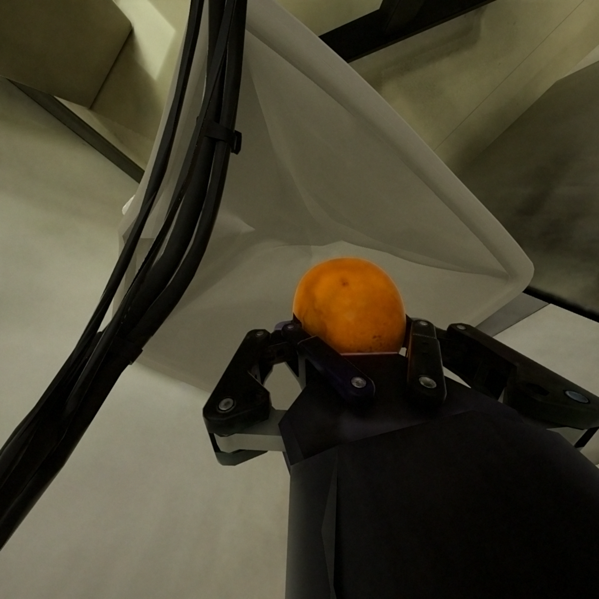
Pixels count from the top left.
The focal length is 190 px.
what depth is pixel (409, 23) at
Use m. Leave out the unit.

0.521

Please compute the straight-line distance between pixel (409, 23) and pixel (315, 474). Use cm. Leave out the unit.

97.0

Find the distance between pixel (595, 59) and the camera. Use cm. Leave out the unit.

50.6

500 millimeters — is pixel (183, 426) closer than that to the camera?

Yes.

